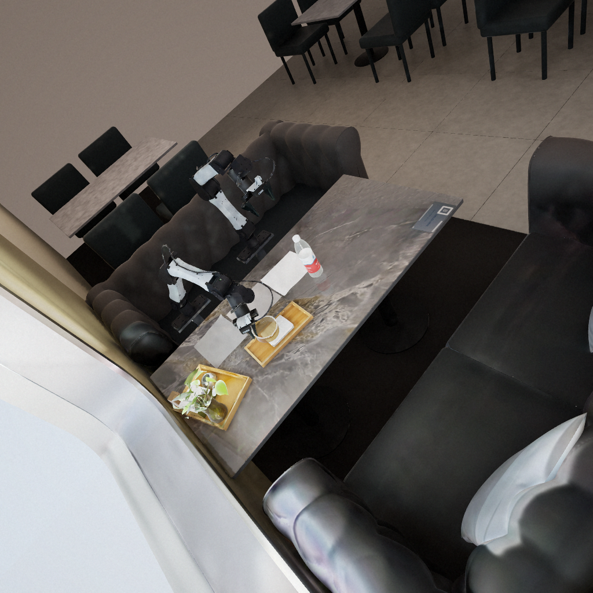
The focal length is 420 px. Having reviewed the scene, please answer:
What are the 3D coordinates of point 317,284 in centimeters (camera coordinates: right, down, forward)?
(8.8, -5.1, 178.4)

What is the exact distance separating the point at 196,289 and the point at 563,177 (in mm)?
1995

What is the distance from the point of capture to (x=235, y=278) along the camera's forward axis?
2.537 meters

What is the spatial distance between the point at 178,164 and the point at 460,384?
8.211ft

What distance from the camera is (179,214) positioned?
2.581 metres

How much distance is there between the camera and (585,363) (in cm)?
141.0

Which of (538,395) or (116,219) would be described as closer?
(538,395)

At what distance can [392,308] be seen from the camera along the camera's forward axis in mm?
2250

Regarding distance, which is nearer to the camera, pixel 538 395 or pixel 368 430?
pixel 538 395

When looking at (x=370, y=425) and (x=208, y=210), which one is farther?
(x=208, y=210)

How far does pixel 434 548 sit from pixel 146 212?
2720mm

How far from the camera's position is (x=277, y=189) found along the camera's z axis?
2.847 meters

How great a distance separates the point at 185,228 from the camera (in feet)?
8.422

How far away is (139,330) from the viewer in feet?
6.553

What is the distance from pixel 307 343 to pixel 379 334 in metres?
0.851

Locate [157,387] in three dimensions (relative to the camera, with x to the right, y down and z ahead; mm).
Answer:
(-601, 393, 1812)

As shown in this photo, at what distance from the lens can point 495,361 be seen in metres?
1.554
